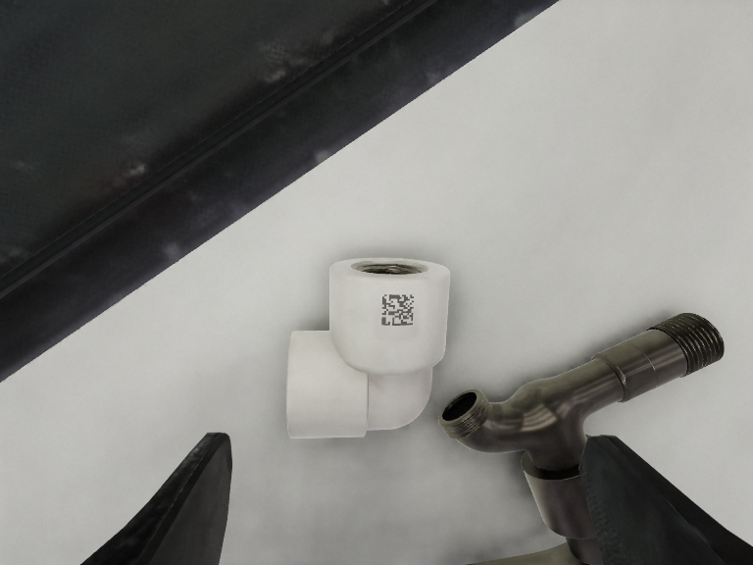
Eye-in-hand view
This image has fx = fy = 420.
Question: Looking at the white pipe fitting, how wide is it?
Options: 3 centimetres | 5 centimetres
Answer: 5 centimetres

Question: How much is the distance from the white pipe fitting seen at 372,353 to the dark metal water faucet seen at 543,421?
Options: 7 centimetres | 4 centimetres | 12 centimetres | 22 centimetres
Answer: 7 centimetres

Question: What's the camera depth reading for the dark metal water faucet seen at 543,421?
Options: 24 centimetres | 15 centimetres | 9 centimetres
Answer: 15 centimetres

